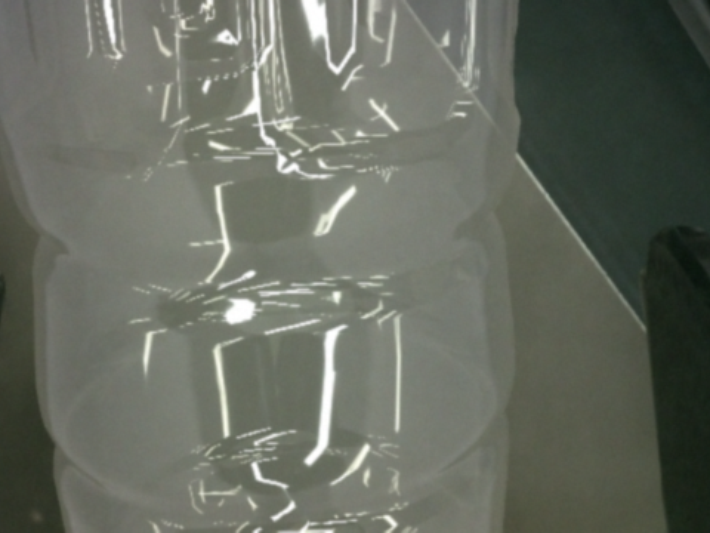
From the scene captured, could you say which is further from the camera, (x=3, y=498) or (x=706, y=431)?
(x=3, y=498)

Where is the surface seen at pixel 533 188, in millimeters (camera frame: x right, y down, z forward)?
(29, -13, 149)

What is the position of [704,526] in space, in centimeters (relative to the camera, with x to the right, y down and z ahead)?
(3.9, 2.9, 10.1)

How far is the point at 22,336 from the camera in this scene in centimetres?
15.9

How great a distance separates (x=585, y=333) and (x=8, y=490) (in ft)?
0.354

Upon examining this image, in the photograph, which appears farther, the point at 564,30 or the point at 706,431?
the point at 564,30

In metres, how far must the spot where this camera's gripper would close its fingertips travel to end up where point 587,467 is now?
0.068

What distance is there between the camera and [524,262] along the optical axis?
0.154 m

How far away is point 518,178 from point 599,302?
0.087ft

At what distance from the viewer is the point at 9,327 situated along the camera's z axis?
0.519 ft

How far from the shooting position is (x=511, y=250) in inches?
6.02

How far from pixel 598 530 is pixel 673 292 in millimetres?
79

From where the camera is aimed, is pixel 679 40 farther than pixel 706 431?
Yes

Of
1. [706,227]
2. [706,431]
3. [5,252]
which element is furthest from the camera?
[706,227]

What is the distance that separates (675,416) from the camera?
11.0 centimetres

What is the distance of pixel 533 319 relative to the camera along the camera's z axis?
15.7 cm

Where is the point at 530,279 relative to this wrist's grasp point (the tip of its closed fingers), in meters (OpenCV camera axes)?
(0.033, -0.004, 0.028)

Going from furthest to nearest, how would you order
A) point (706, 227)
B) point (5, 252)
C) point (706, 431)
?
point (706, 227) > point (5, 252) > point (706, 431)

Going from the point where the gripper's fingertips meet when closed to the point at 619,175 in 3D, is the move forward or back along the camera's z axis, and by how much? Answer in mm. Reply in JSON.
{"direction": "forward", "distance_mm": 49}

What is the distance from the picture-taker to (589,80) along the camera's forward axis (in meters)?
0.169

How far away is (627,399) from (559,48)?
65 mm

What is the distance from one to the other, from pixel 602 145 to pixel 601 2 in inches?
1.04

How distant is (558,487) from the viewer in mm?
169

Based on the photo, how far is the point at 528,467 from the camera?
0.167m

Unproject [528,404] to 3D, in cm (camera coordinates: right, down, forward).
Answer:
(3.1, 2.5, 16.3)

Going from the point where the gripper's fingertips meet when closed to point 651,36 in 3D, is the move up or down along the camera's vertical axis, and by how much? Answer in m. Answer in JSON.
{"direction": "up", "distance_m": 0.048}
